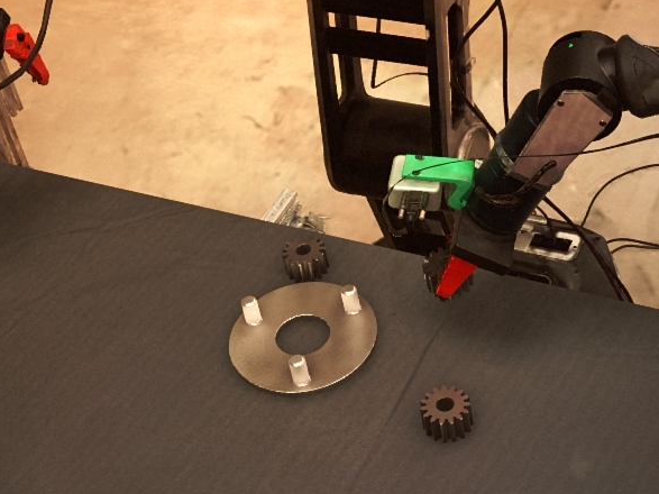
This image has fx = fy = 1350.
<question>What distance separates the silver round plate seen at [344, 313] from the surface at [183, 156]?</question>
<answer>The silver round plate seen at [344, 313] and the surface at [183, 156] are 177 centimetres apart.</answer>
<question>So how far is the surface at [609, 460] from the surface at [342, 120]?</question>
<answer>The vector from the surface at [609, 460] to the surface at [342, 120] has a length of 68 centimetres.</answer>
<question>From the camera's point of view, which is nearer: the surface at [207, 148] or the surface at [609, 460]?</question>
<answer>Between the surface at [207, 148] and the surface at [609, 460], the one closer to the camera is the surface at [609, 460].</answer>
<question>Looking at this photo, is the surface at [420, 238] or the silver round plate seen at [344, 313] farther from where the picture was taken?</question>
<answer>In this photo, of the surface at [420, 238] and the silver round plate seen at [344, 313], the more distant one is the surface at [420, 238].</answer>
